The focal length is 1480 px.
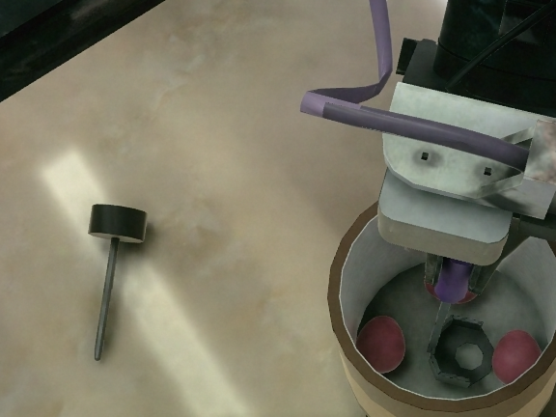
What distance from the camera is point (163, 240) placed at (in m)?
0.82

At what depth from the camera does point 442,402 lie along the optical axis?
2.165ft

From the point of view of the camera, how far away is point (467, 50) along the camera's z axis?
0.53m

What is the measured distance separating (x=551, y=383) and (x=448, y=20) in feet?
0.81

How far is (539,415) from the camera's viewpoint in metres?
0.77

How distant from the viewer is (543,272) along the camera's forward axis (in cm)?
71.6

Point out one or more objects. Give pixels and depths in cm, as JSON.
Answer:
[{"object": "utensil", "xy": [443, 357], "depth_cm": 76.9}]

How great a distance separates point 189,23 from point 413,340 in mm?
235

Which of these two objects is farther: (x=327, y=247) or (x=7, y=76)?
(x=7, y=76)

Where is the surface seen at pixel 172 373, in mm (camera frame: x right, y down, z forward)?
(-57, 89, 796)

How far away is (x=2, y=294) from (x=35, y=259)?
0.03 metres

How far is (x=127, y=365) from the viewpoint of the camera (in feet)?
2.63

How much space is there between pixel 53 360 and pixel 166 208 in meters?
0.10

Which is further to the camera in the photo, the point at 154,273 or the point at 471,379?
the point at 154,273

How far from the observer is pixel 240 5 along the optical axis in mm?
870

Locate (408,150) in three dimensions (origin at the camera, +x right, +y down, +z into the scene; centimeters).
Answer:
(4.1, -1.8, 46.2)

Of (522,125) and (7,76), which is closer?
(522,125)

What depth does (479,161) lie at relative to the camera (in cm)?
46.0
